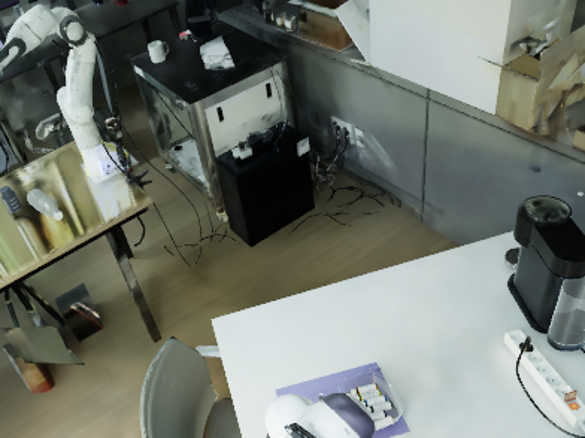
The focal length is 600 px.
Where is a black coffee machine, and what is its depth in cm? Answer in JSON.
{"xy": [569, 254], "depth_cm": 161.5}
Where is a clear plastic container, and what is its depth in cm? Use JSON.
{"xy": [364, 376], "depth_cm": 177.4}
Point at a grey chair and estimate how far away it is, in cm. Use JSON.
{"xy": [208, 434], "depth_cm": 213.4}
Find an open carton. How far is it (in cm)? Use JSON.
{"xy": [554, 64], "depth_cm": 224.9}
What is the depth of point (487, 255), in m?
2.06
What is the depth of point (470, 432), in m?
1.64
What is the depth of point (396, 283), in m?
2.06
